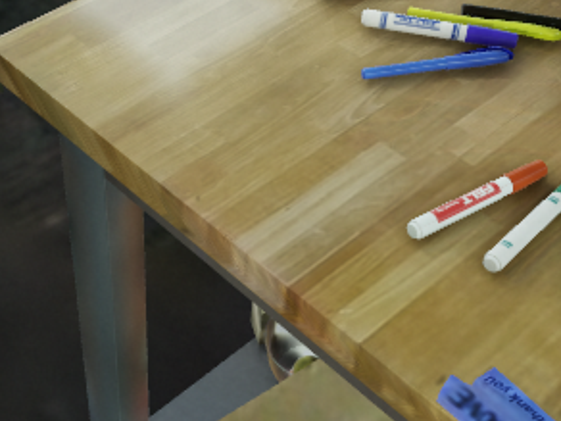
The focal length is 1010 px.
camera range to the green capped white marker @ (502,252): 71.9 cm.
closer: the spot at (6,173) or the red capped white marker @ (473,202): The red capped white marker @ (473,202).
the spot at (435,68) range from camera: 87.2 cm.
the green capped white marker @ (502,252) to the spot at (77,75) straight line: 37.5 cm.
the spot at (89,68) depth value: 84.8 cm.
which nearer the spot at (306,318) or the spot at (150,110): The spot at (306,318).
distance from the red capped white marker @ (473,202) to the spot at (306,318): 15.6 cm.
